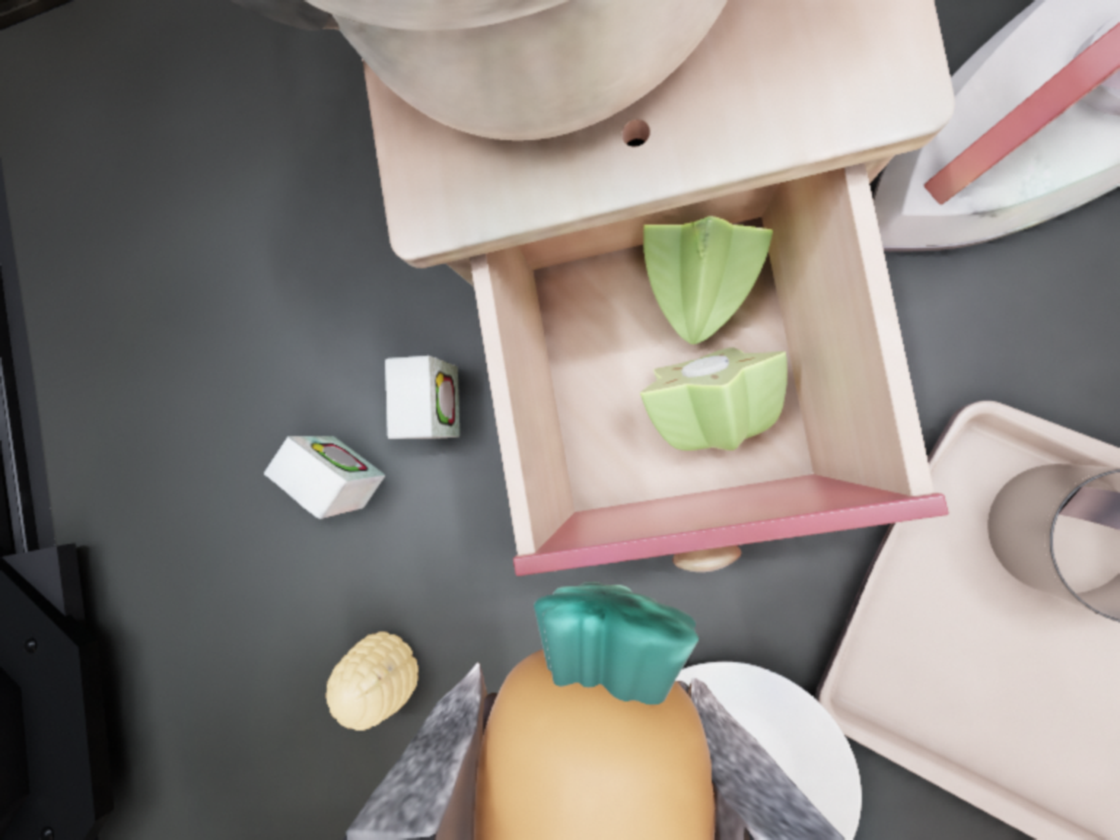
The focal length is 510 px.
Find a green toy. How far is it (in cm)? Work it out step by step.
Pixel: (732, 406)
Edges: (641, 398), (784, 398)
Size in pixels = 784 - 641 = 143 px
Physical size: about 5.3 cm
Depth = focal length * physical size / size in pixels = 510 * 5.3 / 143 = 18.9 cm
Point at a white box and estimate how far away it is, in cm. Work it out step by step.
Pixel: (333, 471)
Edges: (282, 444), (364, 506)
Size in pixels = sqrt((364 - 282)^2 + (506 - 444)^2) = 103 px
Physical size: about 5.0 cm
Depth = focal length * physical size / size in pixels = 510 * 5.0 / 103 = 24.8 cm
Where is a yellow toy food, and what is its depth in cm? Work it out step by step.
Pixel: (362, 687)
Edges: (347, 654), (396, 710)
Size in pixels = sqrt((396 - 347)^2 + (710 - 654)^2) = 74 px
Physical size: about 3.5 cm
Depth = focal length * physical size / size in pixels = 510 * 3.5 / 74 = 24.1 cm
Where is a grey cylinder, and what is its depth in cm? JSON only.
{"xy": [1033, 525], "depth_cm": 18.8}
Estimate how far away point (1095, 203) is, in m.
0.21
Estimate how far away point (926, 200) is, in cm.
20.2
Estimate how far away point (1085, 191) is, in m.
0.20
